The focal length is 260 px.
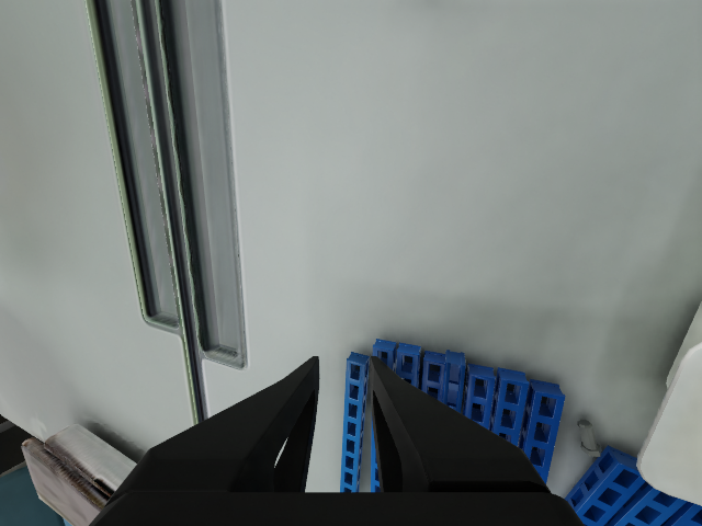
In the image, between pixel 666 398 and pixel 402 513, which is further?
pixel 666 398

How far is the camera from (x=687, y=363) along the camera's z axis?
0.066 metres

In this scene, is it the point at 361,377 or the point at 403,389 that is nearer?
the point at 403,389

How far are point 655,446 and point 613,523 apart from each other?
60mm

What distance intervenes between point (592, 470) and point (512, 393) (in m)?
0.041

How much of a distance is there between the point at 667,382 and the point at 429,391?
8.1 centimetres

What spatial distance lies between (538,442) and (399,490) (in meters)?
0.063

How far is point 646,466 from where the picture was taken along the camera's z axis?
7.5 centimetres

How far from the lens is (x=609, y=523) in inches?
4.06

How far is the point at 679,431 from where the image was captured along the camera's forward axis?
70 mm

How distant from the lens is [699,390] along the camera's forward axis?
0.067m

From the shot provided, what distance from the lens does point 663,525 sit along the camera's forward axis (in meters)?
0.098

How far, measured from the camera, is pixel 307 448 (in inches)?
3.60

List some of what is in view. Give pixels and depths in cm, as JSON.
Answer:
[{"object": "blue bar", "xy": [479, 418], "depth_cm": 11.3}]

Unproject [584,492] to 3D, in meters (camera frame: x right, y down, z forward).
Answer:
(0.094, 0.092, 0.105)

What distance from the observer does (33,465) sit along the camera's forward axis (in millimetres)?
241

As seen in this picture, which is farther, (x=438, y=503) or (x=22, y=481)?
(x=22, y=481)

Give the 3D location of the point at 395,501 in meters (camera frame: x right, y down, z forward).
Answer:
(0.006, 0.034, 0.038)
